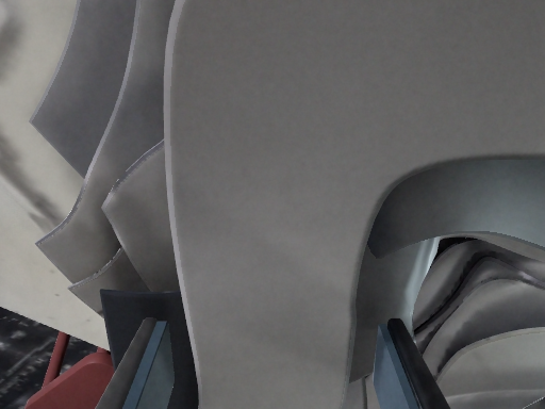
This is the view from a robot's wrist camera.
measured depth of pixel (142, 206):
125 mm
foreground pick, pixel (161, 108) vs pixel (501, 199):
pixel (501, 199)
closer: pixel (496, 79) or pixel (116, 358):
pixel (496, 79)
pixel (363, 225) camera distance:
88 mm
